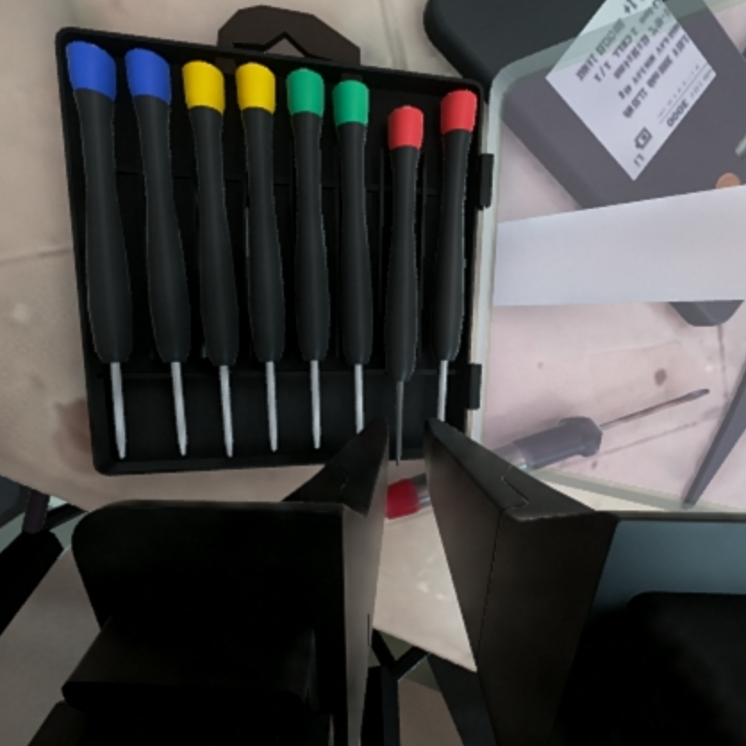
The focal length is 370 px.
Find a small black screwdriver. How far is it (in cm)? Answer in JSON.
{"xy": [402, 363], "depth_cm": 11.8}
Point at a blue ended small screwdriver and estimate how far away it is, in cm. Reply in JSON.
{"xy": [168, 329], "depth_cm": 10.7}
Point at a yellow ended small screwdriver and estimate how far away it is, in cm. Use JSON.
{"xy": [256, 115], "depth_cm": 10.4}
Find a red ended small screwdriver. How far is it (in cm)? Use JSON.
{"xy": [447, 273], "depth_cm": 11.9}
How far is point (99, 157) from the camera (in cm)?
10.0
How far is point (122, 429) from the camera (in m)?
0.11
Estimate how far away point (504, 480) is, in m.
0.07
